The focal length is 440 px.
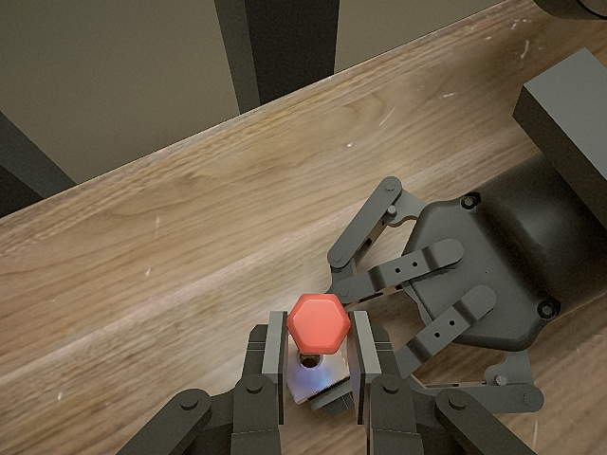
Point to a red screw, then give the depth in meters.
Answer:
(321, 315), 0.165 meters

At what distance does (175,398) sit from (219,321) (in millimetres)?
155

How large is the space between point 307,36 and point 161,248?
0.462 metres

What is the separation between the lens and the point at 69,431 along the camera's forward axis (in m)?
0.257

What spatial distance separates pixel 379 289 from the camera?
223 mm

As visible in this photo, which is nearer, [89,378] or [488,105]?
[89,378]

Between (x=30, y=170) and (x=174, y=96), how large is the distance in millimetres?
838

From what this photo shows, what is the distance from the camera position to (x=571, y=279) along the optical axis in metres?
0.187

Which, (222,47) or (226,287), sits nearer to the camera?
(226,287)

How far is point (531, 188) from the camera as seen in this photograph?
0.644 feet

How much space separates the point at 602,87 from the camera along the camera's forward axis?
156 mm

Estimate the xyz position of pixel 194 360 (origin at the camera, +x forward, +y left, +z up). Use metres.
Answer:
(0.271, 0.067, -0.083)

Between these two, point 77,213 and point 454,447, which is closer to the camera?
point 454,447

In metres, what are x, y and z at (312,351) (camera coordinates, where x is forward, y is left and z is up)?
(0.162, -0.003, -0.046)

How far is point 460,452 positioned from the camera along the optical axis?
125mm

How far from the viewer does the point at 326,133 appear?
1.094 ft

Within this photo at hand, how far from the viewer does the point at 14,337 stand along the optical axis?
0.277 m

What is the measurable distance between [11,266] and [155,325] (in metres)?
0.109
